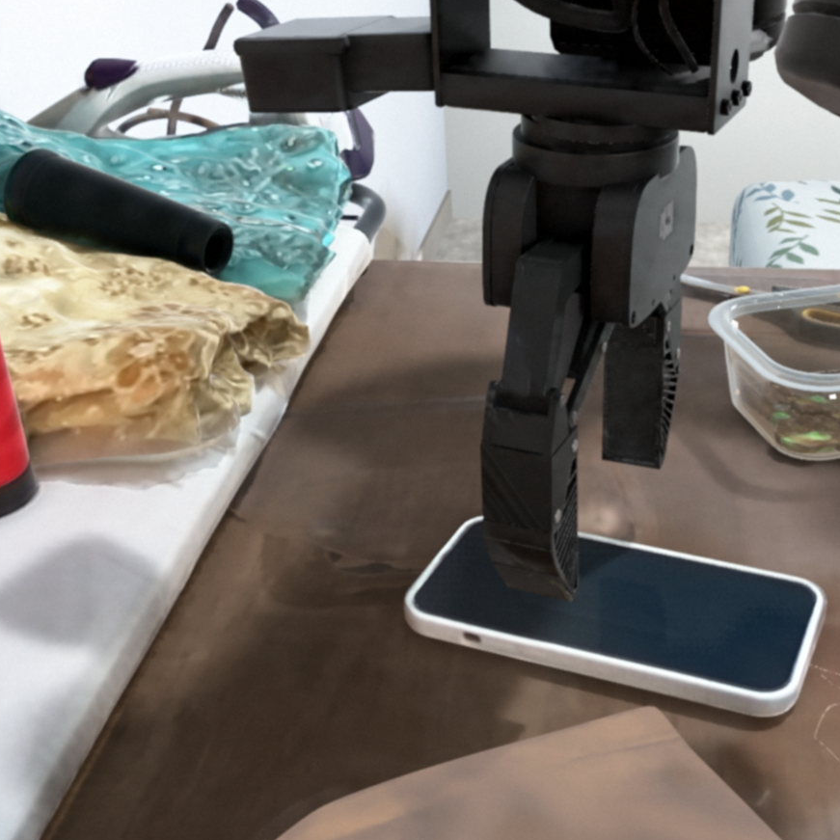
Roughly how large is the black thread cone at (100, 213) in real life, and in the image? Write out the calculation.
True span ≈ 11.8 cm
Edges: (7, 176), (227, 264)
Span in pixels = √((227 − 7)² + (264 − 176)²) = 237 px
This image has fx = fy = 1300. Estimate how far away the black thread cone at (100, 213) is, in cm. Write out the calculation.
Depth = focal length × true span / span in pixels = 1300 × 11.8 / 237 = 64.7 cm
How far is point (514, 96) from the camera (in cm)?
41.7
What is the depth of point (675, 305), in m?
0.526
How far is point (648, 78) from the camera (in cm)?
41.3
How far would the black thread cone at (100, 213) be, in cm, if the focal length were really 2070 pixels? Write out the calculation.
Depth = focal length × true span / span in pixels = 2070 × 11.8 / 237 = 103.1 cm
